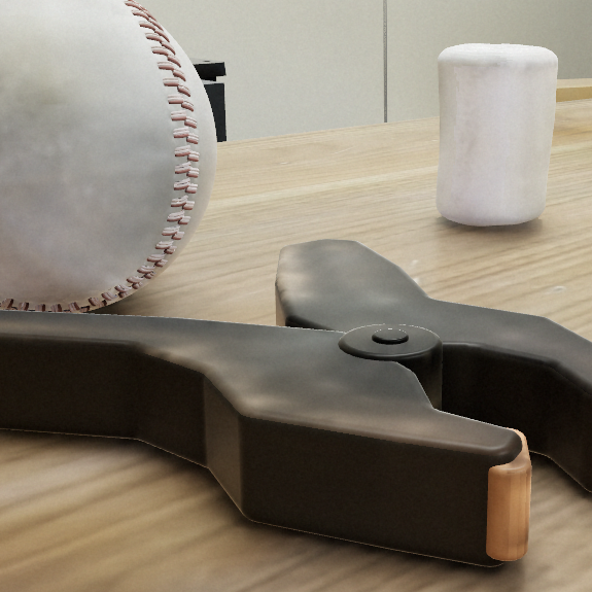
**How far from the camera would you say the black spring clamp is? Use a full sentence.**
In camera coordinates, the black spring clamp has a depth of 0.147 meters.

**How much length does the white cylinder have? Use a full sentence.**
The longest measurement of the white cylinder is around 0.053 meters.

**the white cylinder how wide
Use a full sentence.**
The width of the white cylinder is 0.034 meters.

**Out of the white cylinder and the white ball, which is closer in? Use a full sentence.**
Of the white cylinder and the white ball, the shallower in depth is the white ball.

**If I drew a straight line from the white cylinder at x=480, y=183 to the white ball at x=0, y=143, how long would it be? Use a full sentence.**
The white cylinder at x=480, y=183 and the white ball at x=0, y=143 are 0.154 meters apart.

